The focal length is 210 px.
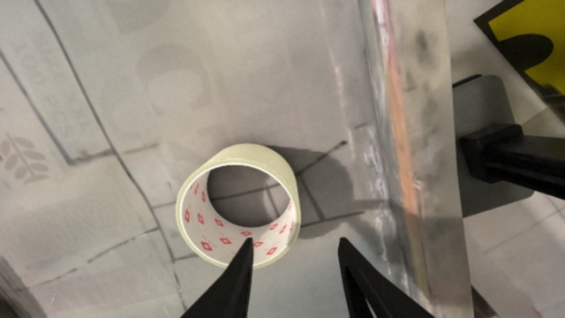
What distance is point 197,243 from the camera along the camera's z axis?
5.97 inches

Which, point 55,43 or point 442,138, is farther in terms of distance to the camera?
point 55,43

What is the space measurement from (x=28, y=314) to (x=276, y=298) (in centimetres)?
26.9

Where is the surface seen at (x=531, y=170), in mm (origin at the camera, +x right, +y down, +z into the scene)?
(626, 28, 532)

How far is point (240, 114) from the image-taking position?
6.82 inches

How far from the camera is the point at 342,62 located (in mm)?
162

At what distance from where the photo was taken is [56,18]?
0.156 m

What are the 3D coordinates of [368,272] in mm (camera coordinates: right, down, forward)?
(37, 49, 92)

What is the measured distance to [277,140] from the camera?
7.03 inches

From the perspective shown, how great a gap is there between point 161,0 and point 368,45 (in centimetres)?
15.3

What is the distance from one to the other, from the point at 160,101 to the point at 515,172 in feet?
2.703

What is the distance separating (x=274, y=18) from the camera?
0.155 m

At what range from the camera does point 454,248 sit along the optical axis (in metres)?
0.157

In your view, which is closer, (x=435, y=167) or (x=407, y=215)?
(x=435, y=167)

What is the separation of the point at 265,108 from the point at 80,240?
221 millimetres

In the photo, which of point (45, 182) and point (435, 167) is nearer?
point (435, 167)

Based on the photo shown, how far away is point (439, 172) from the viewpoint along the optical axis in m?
0.143

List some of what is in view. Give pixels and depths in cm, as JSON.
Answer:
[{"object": "tape roll", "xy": [199, 222], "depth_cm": 16.6}]
